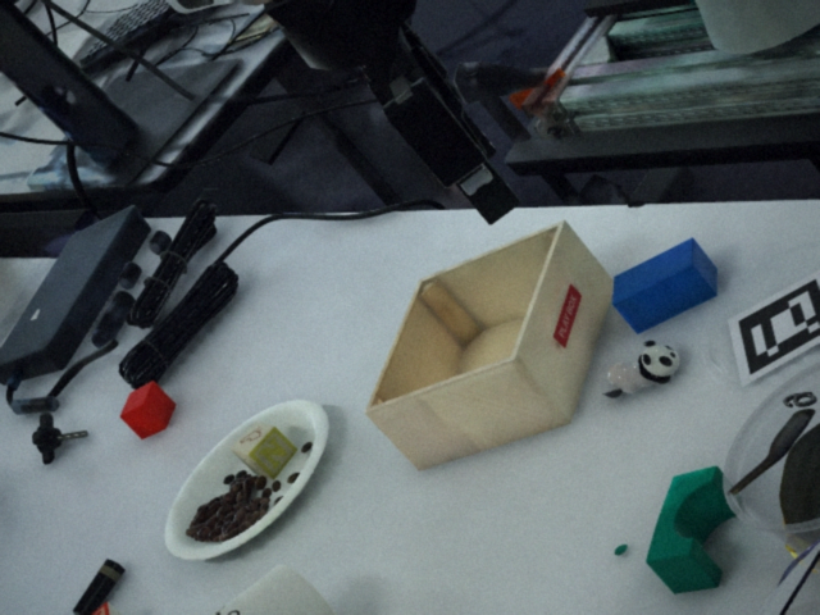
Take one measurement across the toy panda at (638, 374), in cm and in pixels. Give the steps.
Actual size: about 5.2 cm
Edges: (608, 397), (673, 349)
Apparent size = sqrt((673 - 608)^2 + (397 - 349)^2) = 81 px
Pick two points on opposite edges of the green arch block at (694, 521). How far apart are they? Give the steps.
Actual size: about 7.0 cm
Edges: (677, 592), (708, 467)
Apparent size = sqrt((708 - 677)^2 + (592 - 467)^2) = 129 px
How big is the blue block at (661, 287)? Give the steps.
Actual size: about 6.8 cm
Edges: (617, 310), (712, 262)
Apparent size = sqrt((712 - 617)^2 + (310 - 262)^2) = 106 px
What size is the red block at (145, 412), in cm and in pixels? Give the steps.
Actual size: about 4.1 cm
Edges: (130, 428), (165, 393)
Apparent size = sqrt((165 - 130)^2 + (428 - 393)^2) = 49 px
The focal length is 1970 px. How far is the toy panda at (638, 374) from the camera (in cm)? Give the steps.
Distance from the camera = focal length * actual size / apparent size = 1970 * 5.2 / 81 = 126.5 cm
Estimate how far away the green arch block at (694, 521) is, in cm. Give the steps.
Distance from the camera = focal length * actual size / apparent size = 1970 * 7.0 / 129 = 106.9 cm
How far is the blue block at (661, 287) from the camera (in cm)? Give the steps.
Distance from the camera = focal length * actual size / apparent size = 1970 * 6.8 / 106 = 126.4 cm
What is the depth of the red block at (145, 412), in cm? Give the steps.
Distance from the camera = focal length * actual size / apparent size = 1970 * 4.1 / 49 = 164.8 cm
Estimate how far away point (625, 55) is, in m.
1.578
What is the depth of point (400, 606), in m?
1.226
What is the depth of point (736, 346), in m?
1.189
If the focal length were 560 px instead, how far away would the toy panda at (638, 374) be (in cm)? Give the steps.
Distance from the camera = focal length * actual size / apparent size = 560 * 5.2 / 81 = 36.0 cm
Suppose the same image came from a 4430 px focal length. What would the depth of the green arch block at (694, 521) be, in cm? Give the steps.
Distance from the camera = focal length * actual size / apparent size = 4430 * 7.0 / 129 = 240.4 cm
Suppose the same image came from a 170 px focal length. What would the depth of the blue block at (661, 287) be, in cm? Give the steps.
Distance from the camera = focal length * actual size / apparent size = 170 * 6.8 / 106 = 10.9 cm
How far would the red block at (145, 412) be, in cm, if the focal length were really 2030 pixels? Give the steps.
Distance from the camera = focal length * actual size / apparent size = 2030 * 4.1 / 49 = 169.9 cm
